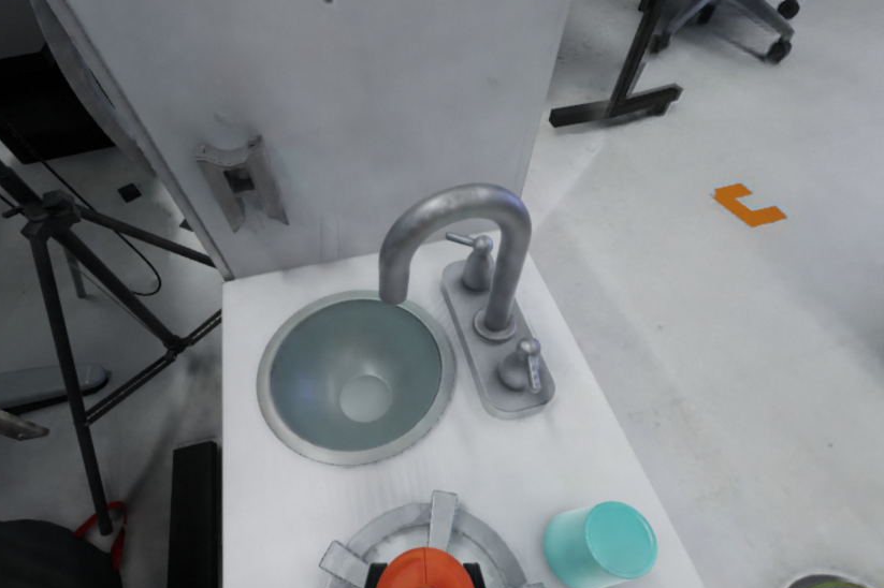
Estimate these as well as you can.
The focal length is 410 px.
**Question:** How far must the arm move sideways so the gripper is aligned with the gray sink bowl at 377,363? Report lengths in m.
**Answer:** The off-center distance of the gray sink bowl from the gripper centerline is 0.045 metres left.

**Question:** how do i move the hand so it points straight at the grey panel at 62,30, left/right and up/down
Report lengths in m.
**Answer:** The sideways and vertical offset from the gripper's axis to the grey panel is 0.212 metres left and 0.282 metres up.

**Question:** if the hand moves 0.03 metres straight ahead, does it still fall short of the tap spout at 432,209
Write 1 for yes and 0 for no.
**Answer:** 1

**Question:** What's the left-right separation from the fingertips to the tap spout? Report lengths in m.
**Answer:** The side-to-side move that centers the gripper on the tap spout is 0.004 metres right.

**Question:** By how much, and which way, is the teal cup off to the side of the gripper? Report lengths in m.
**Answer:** Relative to the jaws, the side-to-side position of the teal cup is 0.096 metres right.

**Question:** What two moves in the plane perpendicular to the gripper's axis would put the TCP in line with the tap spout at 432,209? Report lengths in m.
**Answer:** The sideways and vertical offset from the gripper's axis to the tap spout at 432,209 is 0.004 metres right and 0.169 metres up.

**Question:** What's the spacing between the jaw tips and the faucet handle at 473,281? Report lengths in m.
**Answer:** The faucet handle at 473,281 sits 0.250 metres from the gripper's fingertips.

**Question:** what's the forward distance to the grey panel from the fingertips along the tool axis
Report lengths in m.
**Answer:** The forward distance from the fingertips along the gripper's pointing direction to the grey panel is 0.080 metres.

